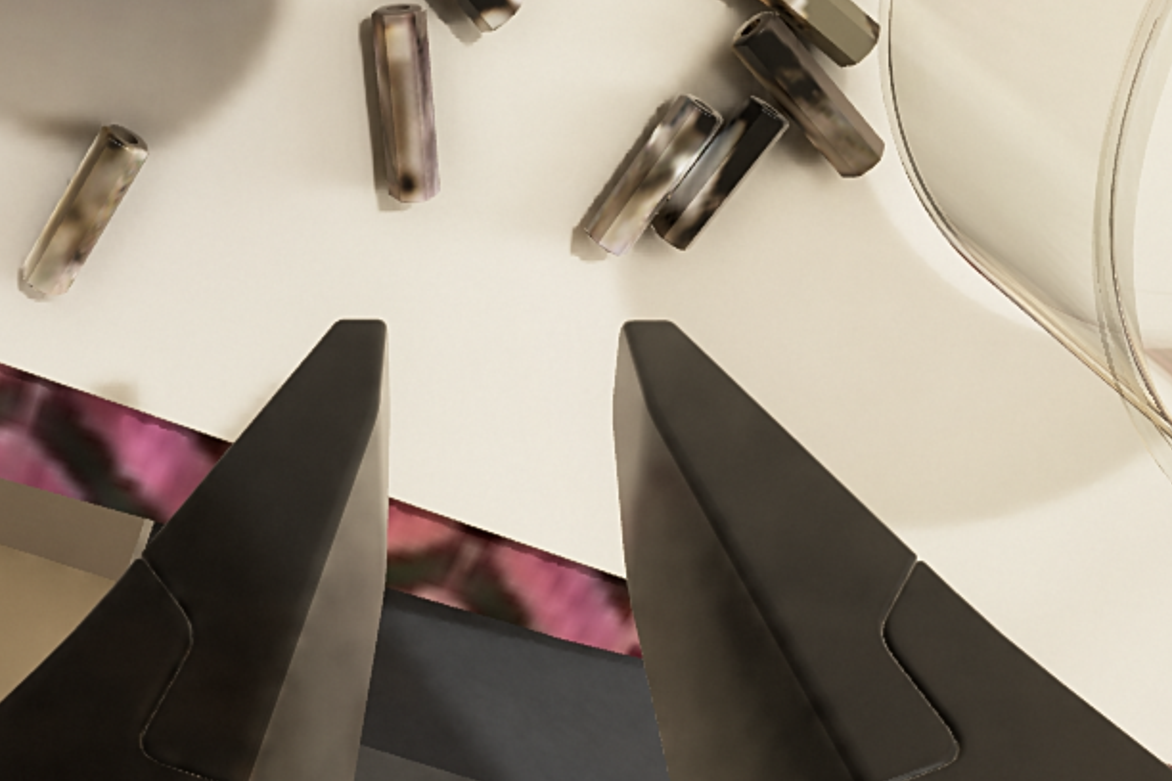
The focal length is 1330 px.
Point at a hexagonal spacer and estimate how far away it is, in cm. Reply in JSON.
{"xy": [406, 43], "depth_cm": 15.3}
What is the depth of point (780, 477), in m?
0.084
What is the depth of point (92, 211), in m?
0.162
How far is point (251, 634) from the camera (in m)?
0.070
